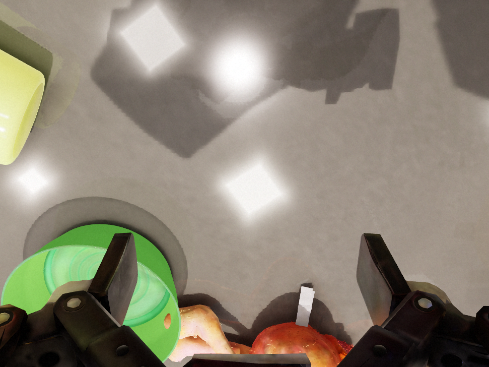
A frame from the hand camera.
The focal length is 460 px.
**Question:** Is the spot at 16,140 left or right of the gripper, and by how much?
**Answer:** 12.4 centimetres left

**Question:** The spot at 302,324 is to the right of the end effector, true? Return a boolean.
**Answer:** true

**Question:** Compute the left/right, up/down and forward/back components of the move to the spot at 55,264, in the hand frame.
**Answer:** 14.0 centimetres left, then 10.2 centimetres down, then 12.3 centimetres forward

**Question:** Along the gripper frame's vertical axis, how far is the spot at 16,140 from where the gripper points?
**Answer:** 1.2 centimetres up

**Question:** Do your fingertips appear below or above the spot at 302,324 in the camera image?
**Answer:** above

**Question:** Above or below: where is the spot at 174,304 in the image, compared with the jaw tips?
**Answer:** below

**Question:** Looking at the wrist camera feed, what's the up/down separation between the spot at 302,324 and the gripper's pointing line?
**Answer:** 14.2 centimetres down

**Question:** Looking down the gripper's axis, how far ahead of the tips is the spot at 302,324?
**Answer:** ~10.2 centimetres

